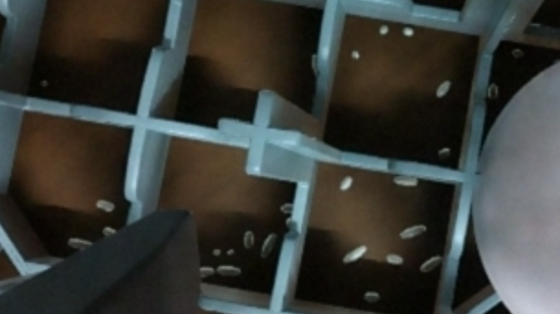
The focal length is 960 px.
need to line the fingers up with the point at (x=531, y=54), which way, left or right? -> right
Along the approach axis, how far is the point at (x=531, y=54) ahead of the jaws, in cm? No need to be exact. -> 14 cm
